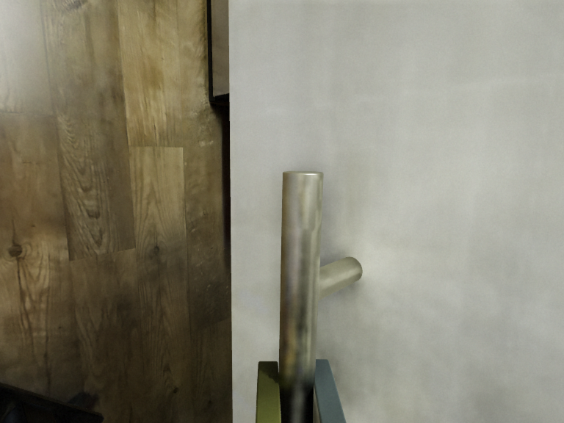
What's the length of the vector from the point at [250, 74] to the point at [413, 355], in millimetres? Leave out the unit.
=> 132
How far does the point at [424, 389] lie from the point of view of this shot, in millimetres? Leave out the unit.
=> 106
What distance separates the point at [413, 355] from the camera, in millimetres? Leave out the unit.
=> 107
